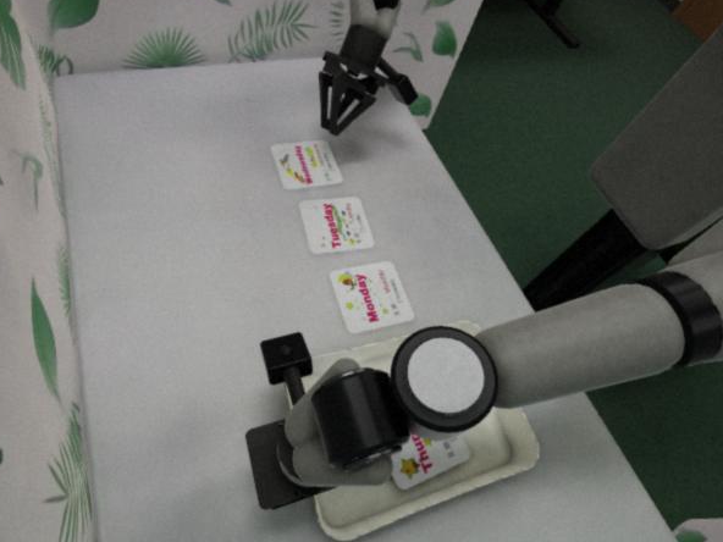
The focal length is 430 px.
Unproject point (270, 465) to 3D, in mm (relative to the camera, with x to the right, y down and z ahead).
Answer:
(-77, 165, 359)

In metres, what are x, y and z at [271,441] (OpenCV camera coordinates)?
(-0.078, 0.148, 0.369)

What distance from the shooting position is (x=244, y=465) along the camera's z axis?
1.504ft

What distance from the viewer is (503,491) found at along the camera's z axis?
502mm

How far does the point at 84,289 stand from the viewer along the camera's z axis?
521 mm

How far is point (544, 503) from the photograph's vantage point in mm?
505

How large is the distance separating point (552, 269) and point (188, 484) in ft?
2.727

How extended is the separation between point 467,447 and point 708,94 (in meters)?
0.515

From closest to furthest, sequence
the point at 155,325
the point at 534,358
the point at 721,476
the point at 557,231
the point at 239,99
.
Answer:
1. the point at 534,358
2. the point at 155,325
3. the point at 239,99
4. the point at 721,476
5. the point at 557,231

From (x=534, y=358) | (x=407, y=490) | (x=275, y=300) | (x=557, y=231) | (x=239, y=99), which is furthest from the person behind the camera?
(x=557, y=231)

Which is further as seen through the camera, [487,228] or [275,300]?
[487,228]

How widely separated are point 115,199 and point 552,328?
0.583 metres

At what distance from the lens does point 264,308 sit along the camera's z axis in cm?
55.8

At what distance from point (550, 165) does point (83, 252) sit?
6.523 feet

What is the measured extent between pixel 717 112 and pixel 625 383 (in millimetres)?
1226

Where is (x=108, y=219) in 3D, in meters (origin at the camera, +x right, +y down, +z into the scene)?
(-0.344, -0.070, 0.577)

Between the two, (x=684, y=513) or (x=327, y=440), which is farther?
(x=684, y=513)

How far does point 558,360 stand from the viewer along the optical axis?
0.259m

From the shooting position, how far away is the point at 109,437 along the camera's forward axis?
0.445m

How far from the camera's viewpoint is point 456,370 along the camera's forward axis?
0.252 meters

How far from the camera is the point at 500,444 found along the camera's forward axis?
526mm

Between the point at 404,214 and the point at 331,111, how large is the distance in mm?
192
